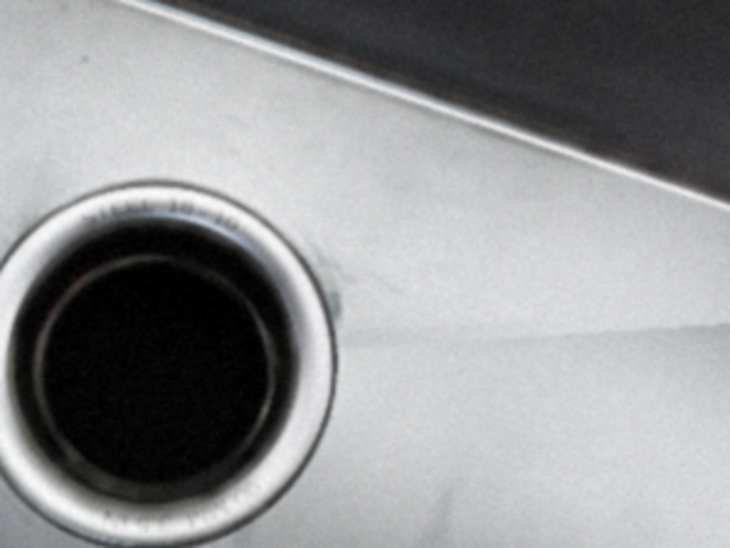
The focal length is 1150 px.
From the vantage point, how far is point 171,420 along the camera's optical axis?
48.5 centimetres

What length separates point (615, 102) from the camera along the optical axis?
0.35 metres

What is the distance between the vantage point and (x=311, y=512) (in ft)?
1.18

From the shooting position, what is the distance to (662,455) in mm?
377

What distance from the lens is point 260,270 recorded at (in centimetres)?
37.2

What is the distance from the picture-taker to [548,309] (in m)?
0.38

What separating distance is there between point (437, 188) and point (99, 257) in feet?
0.39

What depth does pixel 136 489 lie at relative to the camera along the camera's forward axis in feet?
1.29

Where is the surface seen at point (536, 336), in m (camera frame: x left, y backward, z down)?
(-0.054, -0.379, 0.020)

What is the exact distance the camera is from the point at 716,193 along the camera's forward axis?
389mm

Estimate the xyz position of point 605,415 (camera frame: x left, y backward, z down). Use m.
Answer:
(-0.075, -0.377, 0.044)

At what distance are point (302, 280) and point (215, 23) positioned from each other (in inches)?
3.49

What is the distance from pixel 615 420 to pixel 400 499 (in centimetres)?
7.3

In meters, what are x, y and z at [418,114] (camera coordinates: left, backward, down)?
(-0.017, -0.378, -0.052)

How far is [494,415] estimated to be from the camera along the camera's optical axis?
0.37 meters
